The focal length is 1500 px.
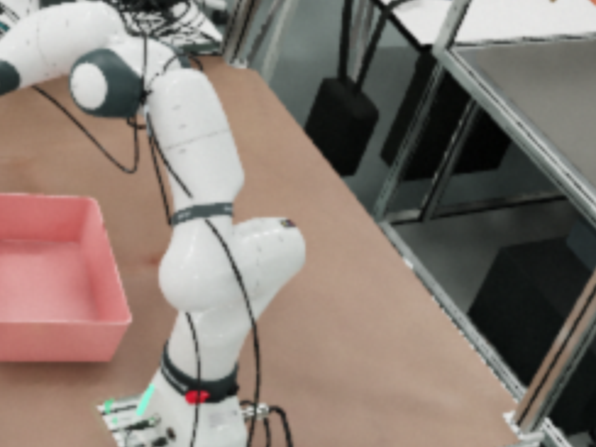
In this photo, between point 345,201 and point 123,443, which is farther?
point 345,201

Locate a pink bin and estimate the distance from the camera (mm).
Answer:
(30,243), 2709 mm

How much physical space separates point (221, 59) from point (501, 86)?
74.3 centimetres

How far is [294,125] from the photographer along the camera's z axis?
3274 millimetres

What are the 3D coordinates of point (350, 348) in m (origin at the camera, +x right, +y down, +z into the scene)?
(0.096, 0.229, 2.764)

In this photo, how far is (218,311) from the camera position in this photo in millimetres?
2307

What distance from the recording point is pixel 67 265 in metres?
2.69

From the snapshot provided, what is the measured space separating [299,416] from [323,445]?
7.1 cm

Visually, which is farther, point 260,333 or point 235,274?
point 260,333

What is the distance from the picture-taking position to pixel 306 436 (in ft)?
8.38

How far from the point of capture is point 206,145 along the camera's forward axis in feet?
7.25

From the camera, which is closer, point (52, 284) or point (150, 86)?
point (150, 86)

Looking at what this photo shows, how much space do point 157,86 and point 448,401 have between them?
87.4cm

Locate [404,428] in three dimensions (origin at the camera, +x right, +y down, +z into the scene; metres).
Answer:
(0.186, 0.359, 2.643)

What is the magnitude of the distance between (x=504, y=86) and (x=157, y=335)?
1.42 m

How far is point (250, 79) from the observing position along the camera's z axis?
11.038ft

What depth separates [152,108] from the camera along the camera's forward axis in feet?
7.33

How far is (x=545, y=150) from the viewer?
3.54 m
